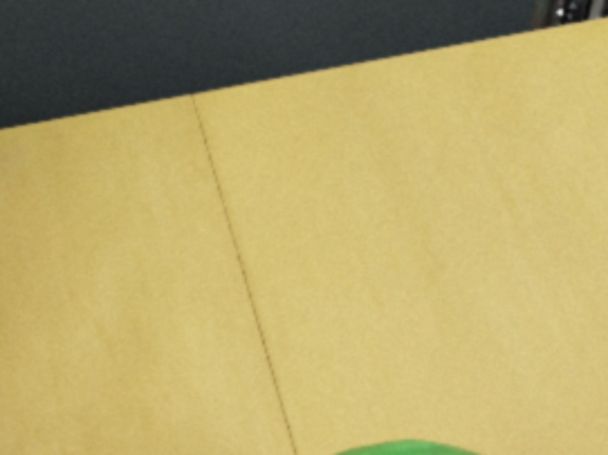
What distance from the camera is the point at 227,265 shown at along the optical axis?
0.394 m

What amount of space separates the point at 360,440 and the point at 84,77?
0.242 m

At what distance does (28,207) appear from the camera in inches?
16.44

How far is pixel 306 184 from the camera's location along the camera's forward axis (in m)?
0.421

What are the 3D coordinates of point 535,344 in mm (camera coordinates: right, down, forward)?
(82, 42, 365)

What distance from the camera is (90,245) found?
1.322 ft

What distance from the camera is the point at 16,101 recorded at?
1.637ft

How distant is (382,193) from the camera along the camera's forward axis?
416 mm

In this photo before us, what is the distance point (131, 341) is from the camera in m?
0.372

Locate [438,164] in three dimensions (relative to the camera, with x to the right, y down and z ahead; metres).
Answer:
(0.055, -0.025, 0.426)

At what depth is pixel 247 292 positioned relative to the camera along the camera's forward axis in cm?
38.5

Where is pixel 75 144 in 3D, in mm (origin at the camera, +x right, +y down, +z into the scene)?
(-94, -33, 441)

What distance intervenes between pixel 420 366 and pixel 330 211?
80mm

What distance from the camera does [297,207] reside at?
1.355ft
